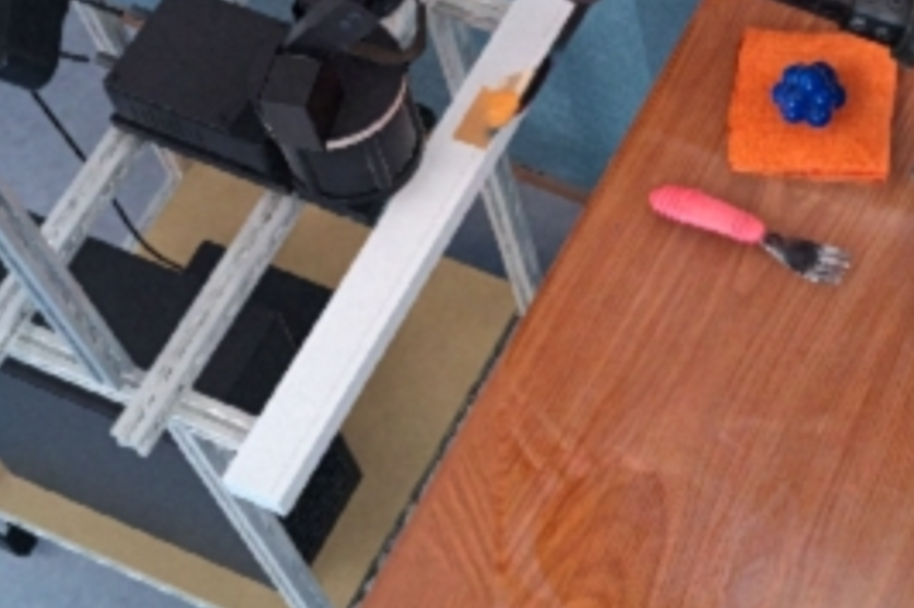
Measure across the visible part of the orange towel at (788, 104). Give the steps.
Actual span ≈ 10.4 cm
Edges: (732, 101), (892, 112)
Apparent span = sqrt((892 - 732)^2 + (112 - 101)^2) = 160 px
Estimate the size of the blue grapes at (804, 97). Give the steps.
Actual span ≈ 4.6 cm
Edges: (783, 119), (834, 68)
Apparent span = sqrt((834 - 783)^2 + (119 - 68)^2) = 72 px
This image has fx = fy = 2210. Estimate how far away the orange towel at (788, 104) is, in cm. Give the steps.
Depth = focal length * actual span / apparent span = 2210 * 10.4 / 160 = 143.7 cm
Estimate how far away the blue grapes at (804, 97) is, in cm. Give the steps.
Depth = focal length * actual span / apparent span = 2210 * 4.6 / 72 = 141.2 cm
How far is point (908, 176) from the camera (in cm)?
140.3
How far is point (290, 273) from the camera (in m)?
1.905
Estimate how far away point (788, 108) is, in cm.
140.2
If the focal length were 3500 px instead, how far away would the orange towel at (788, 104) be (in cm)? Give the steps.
Depth = focal length * actual span / apparent span = 3500 * 10.4 / 160 = 227.5 cm
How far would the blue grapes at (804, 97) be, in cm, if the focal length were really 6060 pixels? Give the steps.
Depth = focal length * actual span / apparent span = 6060 * 4.6 / 72 = 387.2 cm
